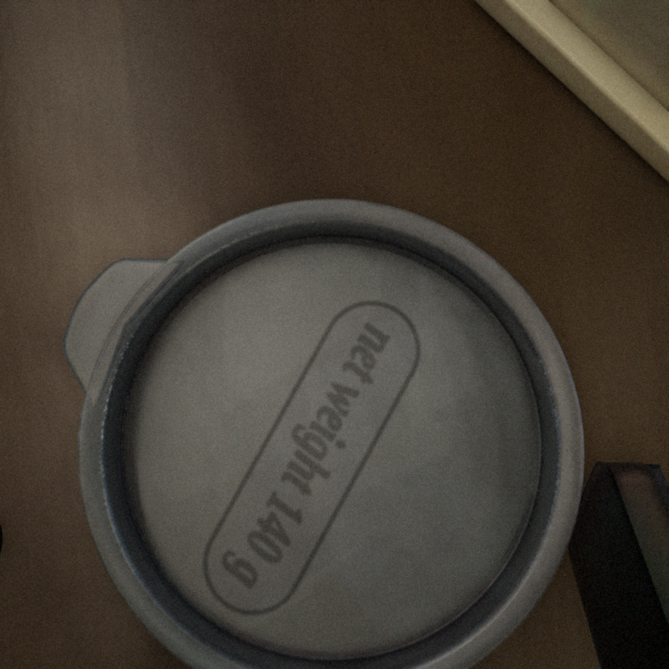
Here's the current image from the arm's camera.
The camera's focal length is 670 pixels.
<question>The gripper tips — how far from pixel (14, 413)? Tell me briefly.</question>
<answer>Measured from the fingertips, pixel (14, 413) is 7.2 centimetres away.</answer>
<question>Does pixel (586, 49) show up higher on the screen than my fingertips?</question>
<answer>Yes.</answer>
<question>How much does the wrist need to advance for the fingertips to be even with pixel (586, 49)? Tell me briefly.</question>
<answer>The approach-axis offset between the TCP and pixel (586, 49) is 7.3 centimetres.</answer>
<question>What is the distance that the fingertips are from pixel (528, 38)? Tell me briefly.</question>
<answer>Measured from the fingertips, pixel (528, 38) is 10.0 centimetres away.</answer>
